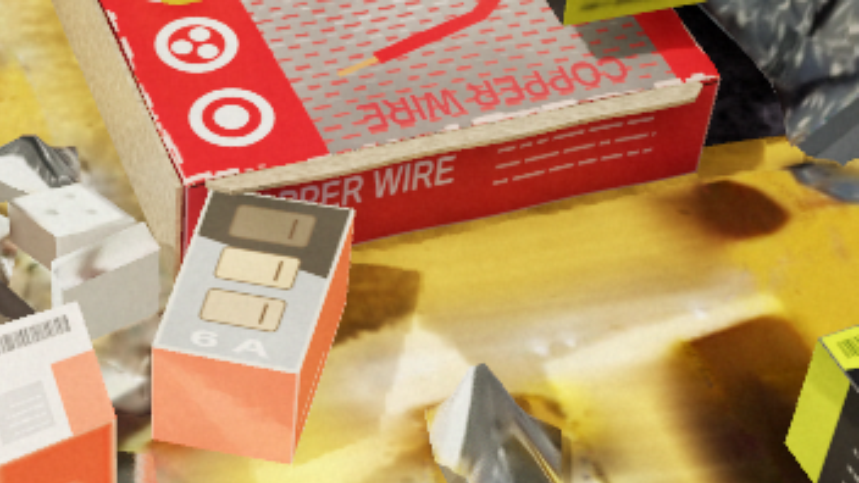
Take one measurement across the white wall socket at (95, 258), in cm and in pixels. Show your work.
True size ≈ 6.3 cm
Edge pixels: (50, 190), (136, 319)
Apparent size = √((136 - 50)² + (319 - 190)²) = 155 px
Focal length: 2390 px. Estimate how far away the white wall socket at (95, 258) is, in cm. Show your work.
Depth = focal length × true size / apparent size = 2390 × 6.3 / 155 = 97.1 cm
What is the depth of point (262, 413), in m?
0.855
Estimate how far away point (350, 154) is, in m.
0.906
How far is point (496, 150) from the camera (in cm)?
93.4
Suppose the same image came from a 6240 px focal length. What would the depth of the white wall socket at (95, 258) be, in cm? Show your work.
Depth = focal length × true size / apparent size = 6240 × 6.3 / 155 = 253.6 cm
